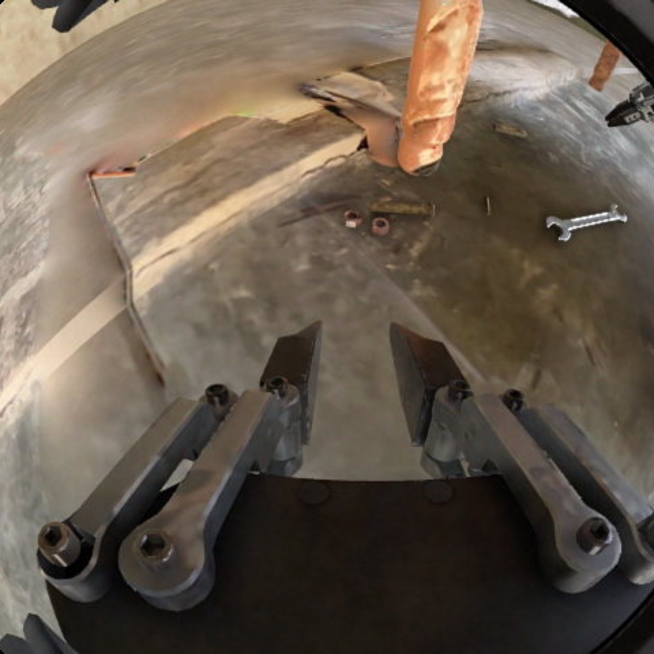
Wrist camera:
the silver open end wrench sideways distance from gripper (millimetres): right: 275
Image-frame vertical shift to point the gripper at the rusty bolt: up
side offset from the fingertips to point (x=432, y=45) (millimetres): right: 70
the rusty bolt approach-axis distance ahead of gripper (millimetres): 200
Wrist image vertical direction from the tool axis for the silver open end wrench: up
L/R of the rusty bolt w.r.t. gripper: right
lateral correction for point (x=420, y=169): right
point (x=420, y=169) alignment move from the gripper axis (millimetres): right: 81 and up: 92
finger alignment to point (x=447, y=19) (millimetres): right: 78 and up: 216
